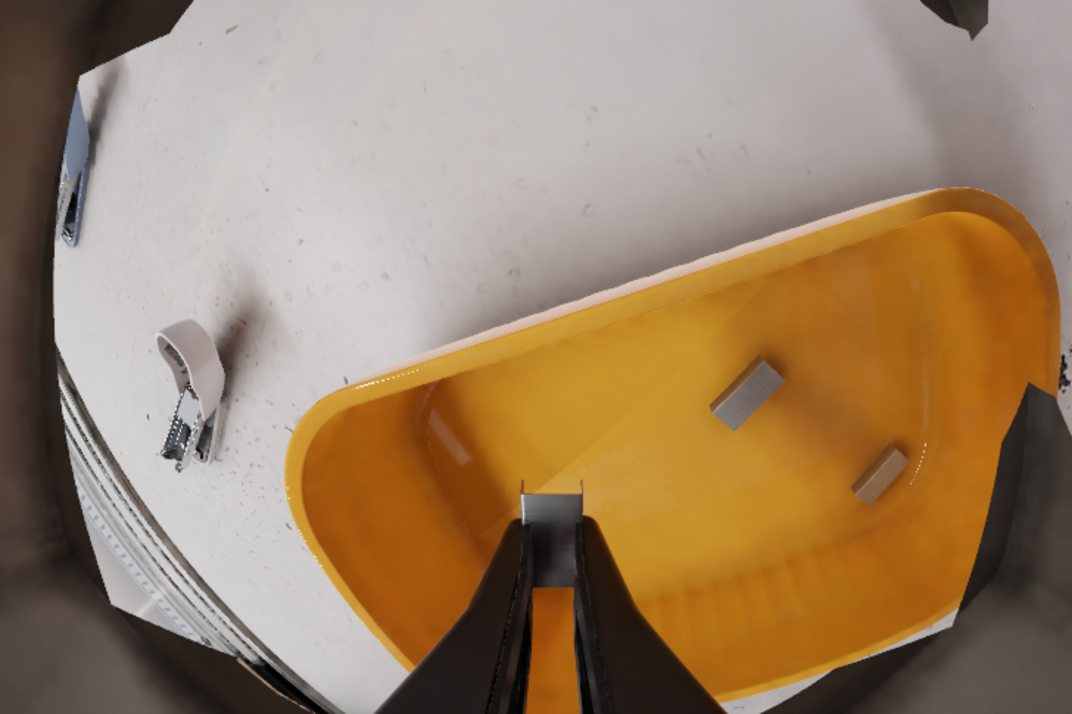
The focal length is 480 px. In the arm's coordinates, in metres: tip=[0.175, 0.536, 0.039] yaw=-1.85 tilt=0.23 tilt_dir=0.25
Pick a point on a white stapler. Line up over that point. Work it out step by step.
White stapler: at (195, 370)
Going straight down, the gripper lands at: (577, 394)
Error right in the picture: about -0.150 m
Error up in the picture: about 0.012 m
Picture right, in the arm's axes = (cos(yaw), sin(yaw)) = (cos(-1.85), sin(-1.85)) = (-0.276, -0.961)
Picture up, in the arm's axes = (-sin(yaw), cos(yaw)) = (0.961, -0.276)
Move = error right * picture right + error up * picture up = -0.150 * (-0.276, -0.961) + 0.012 * (0.961, -0.276) = (0.053, 0.141) m
Goal = tip + move = (0.175, 0.536) + (0.053, 0.141) = (0.228, 0.677) m
Length of the move = sqrt(0.053^2 + 0.141^2) = 0.151 m
Lined up to begin with (within 0.02 m)? 0.151 >= 0.02, so no
